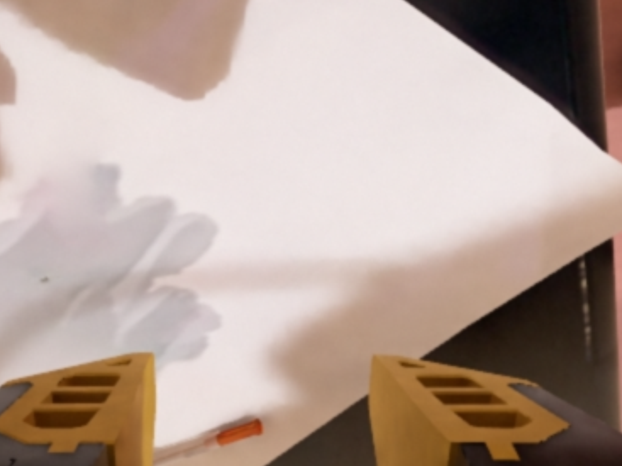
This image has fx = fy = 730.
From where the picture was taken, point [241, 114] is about 211 mm away.
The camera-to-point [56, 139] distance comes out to 210 mm.
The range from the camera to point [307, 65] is 201 mm.
